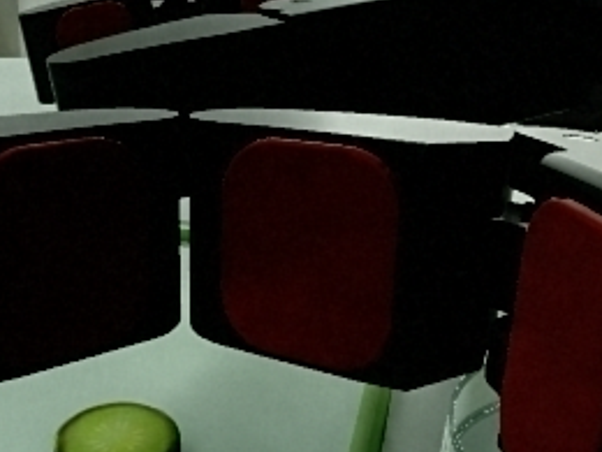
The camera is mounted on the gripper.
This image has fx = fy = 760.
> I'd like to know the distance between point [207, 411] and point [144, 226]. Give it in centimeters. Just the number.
9.8
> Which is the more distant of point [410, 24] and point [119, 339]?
point [410, 24]
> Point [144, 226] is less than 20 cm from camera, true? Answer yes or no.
yes
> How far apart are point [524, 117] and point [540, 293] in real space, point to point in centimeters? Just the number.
13.7
